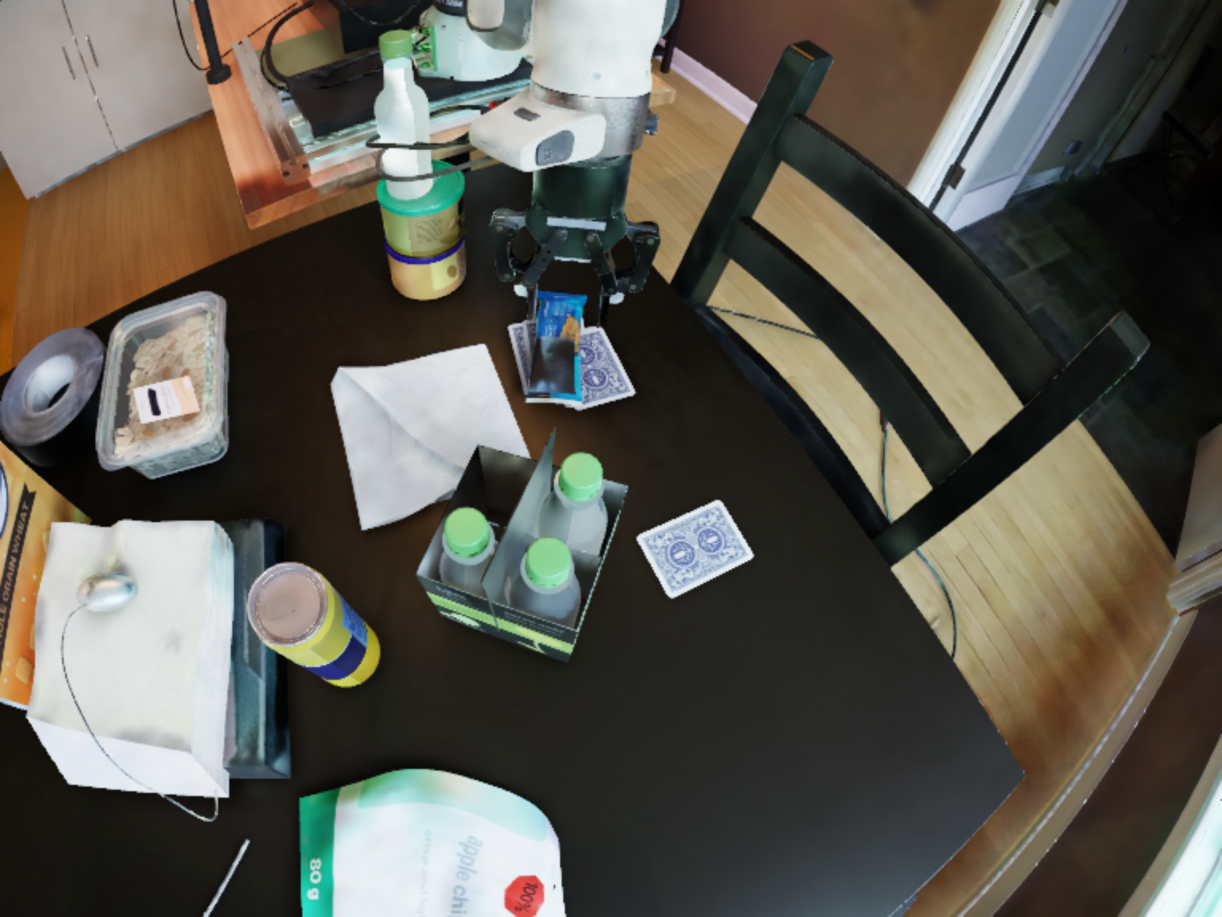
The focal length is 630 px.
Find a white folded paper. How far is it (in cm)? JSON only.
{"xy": [436, 406], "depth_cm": 57.7}
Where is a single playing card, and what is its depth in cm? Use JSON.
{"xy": [696, 553], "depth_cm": 54.2}
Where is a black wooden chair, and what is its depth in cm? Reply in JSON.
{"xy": [867, 362], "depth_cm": 57.1}
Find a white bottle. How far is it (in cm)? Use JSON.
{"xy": [406, 109], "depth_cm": 45.4}
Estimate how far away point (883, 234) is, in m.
0.510
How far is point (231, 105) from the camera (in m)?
0.858
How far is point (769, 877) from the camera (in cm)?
41.3
